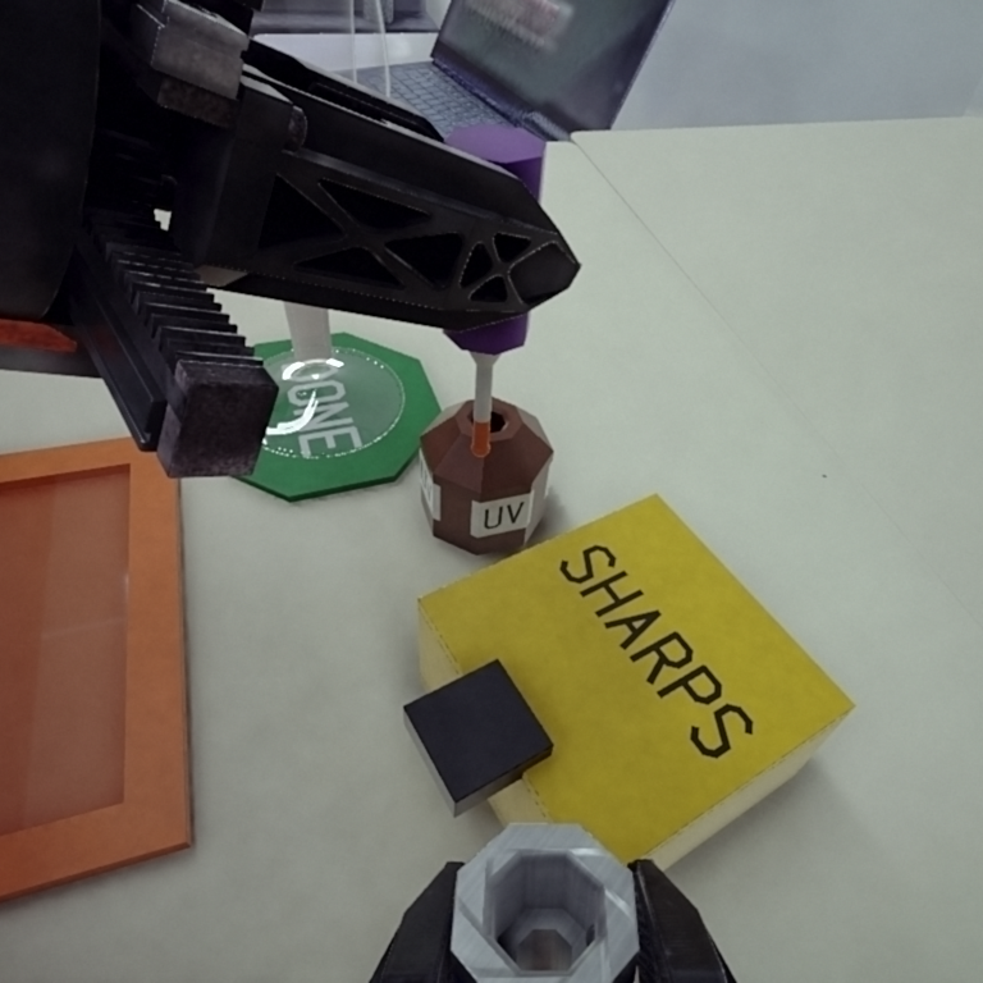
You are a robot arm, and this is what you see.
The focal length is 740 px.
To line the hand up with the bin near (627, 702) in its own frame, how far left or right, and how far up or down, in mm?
21 to the right and 11 down

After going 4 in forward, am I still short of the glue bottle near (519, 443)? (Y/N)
Y

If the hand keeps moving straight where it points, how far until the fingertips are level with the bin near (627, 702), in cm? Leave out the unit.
6.6

